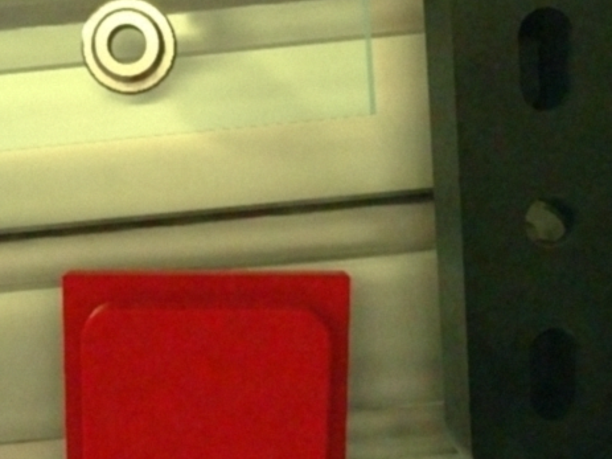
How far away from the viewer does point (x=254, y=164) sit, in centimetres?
10.1
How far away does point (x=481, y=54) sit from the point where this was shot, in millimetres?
84
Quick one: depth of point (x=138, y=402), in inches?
3.1
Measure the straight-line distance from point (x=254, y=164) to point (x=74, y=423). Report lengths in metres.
0.041
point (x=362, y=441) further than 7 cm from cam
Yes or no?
Yes.
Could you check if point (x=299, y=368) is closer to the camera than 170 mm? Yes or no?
Yes.
